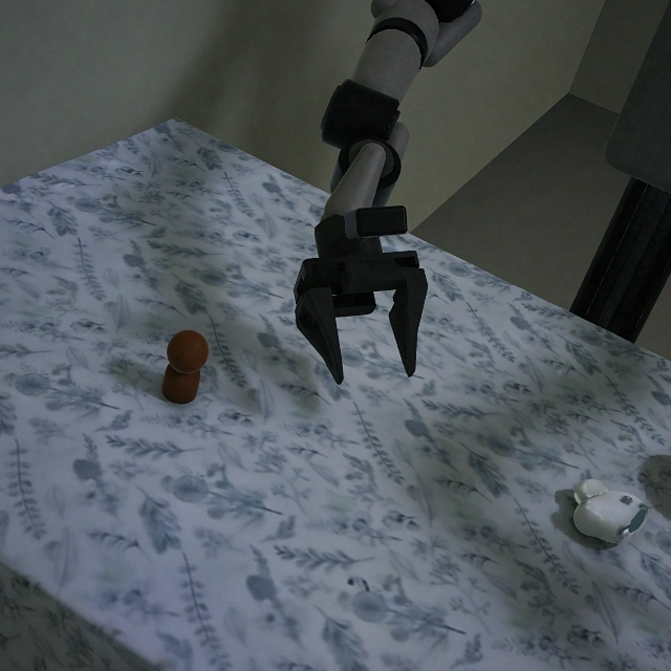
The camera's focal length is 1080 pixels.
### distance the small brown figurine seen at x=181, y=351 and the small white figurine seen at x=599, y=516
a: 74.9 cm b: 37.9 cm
b: 37.9 cm

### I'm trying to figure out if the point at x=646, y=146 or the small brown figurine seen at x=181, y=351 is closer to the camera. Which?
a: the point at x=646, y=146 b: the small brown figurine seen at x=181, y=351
b: the small brown figurine seen at x=181, y=351

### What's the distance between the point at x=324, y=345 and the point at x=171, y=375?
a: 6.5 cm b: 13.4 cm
b: 13.4 cm

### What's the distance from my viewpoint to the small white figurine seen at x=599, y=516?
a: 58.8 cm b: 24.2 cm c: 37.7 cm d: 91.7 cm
d: 91.7 cm

